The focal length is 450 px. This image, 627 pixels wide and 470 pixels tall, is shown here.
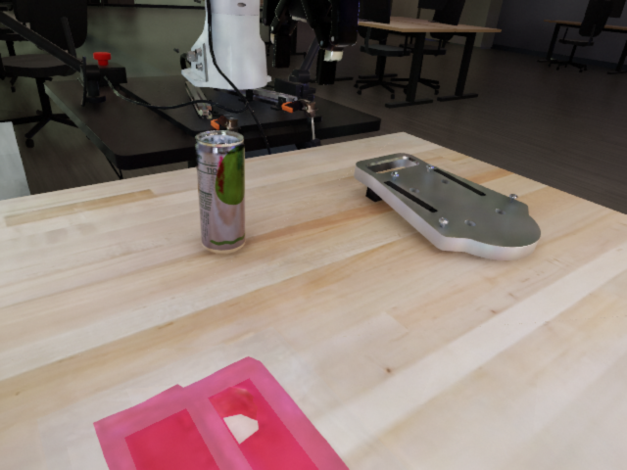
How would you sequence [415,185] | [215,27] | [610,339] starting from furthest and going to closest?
[215,27], [415,185], [610,339]

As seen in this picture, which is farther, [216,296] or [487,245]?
[487,245]

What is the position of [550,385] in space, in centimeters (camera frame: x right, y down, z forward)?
(20.2, 12.8, 38.6)

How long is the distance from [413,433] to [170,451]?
17.3 centimetres

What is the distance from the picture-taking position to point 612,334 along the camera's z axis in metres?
0.451

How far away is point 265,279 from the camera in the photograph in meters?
0.495

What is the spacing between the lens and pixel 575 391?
1.252ft

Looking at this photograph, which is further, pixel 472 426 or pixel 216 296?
pixel 216 296

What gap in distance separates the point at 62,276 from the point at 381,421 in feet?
1.170

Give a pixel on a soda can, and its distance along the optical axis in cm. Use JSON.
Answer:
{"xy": [223, 178], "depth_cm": 48.4}

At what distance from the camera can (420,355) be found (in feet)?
1.334

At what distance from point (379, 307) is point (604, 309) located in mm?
247

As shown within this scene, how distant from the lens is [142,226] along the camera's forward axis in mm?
580

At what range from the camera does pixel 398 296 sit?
0.484 m

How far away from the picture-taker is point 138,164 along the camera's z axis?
0.750m

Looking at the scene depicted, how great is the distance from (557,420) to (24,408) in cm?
40.4

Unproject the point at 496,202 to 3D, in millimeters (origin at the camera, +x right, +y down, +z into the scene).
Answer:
(263, -47, 652)

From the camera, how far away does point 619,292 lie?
0.519 m
